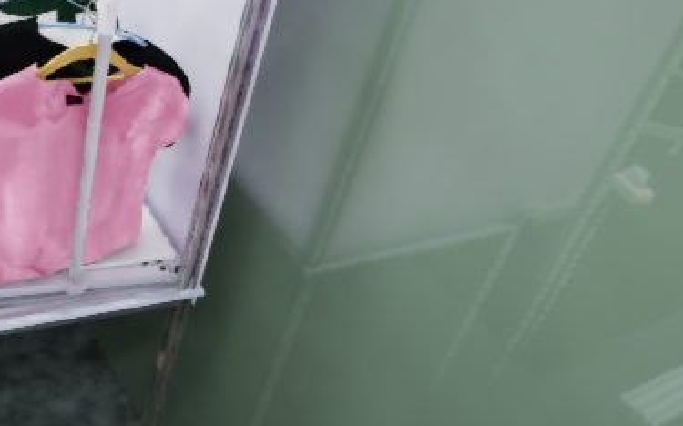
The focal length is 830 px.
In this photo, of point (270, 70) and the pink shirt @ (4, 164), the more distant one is point (270, 70).
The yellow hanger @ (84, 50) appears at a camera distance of 1.34 meters.
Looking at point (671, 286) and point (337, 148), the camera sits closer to point (671, 286).
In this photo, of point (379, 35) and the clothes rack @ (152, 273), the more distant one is the clothes rack @ (152, 273).
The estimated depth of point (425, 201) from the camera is 1.34 meters.
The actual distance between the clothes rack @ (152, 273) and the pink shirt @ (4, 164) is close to 0.39 meters.
